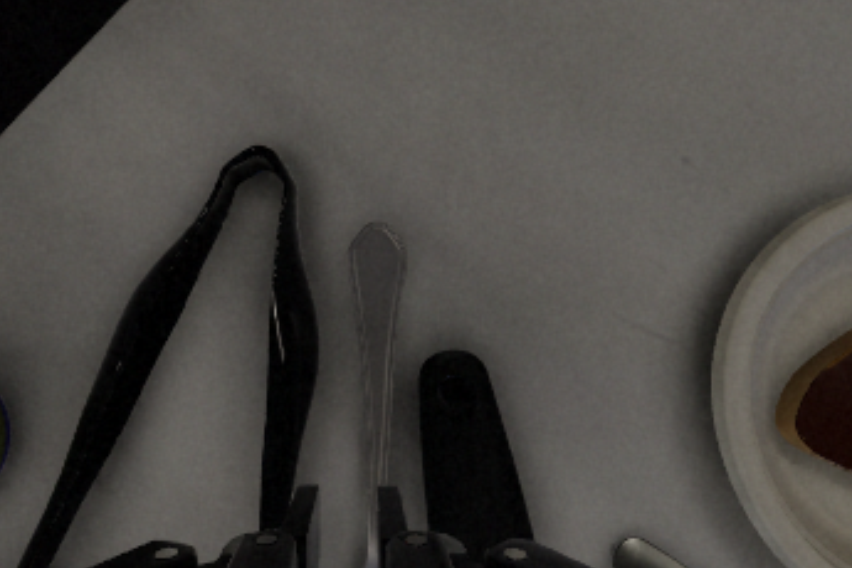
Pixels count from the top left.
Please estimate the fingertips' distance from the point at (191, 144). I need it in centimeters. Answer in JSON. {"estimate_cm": 14.7}
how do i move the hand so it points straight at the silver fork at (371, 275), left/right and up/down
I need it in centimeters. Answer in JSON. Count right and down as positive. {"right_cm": 0.8, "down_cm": -7.3}
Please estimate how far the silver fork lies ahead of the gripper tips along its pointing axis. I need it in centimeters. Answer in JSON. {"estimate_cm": 3.8}
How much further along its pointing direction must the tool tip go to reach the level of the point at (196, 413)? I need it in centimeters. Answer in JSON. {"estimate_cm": 4.1}
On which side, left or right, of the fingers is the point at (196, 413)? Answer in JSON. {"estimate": "left"}
